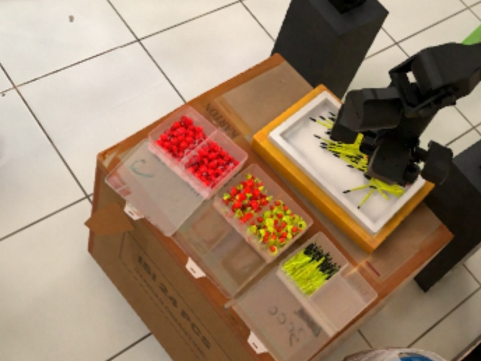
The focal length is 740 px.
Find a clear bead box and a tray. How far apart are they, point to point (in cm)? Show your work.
Clear bead box: at (155, 182), depth ~ 112.2 cm
Tray: at (305, 165), depth ~ 118.6 cm
Gap across the image ~ 23.0 cm
Depth gap = 118.6 - 112.2 = 6.4 cm
Straight-line distance = sqrt(gap across the image**2 + depth gap**2) = sqrt(23.0**2 + 6.4**2) = 23.9 cm
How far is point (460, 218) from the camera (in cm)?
136.7
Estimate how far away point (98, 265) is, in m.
1.401
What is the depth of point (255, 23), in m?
1.865
